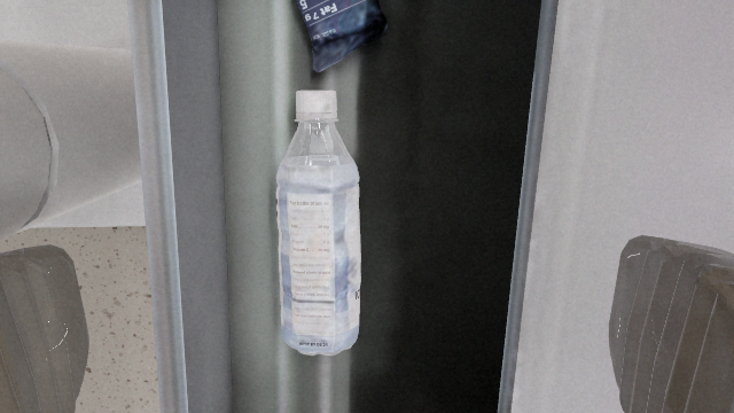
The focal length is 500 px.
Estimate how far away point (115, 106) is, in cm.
47.4
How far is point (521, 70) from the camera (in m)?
0.396
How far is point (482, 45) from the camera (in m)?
0.391
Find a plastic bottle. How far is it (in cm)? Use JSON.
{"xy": [312, 178], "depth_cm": 34.6}
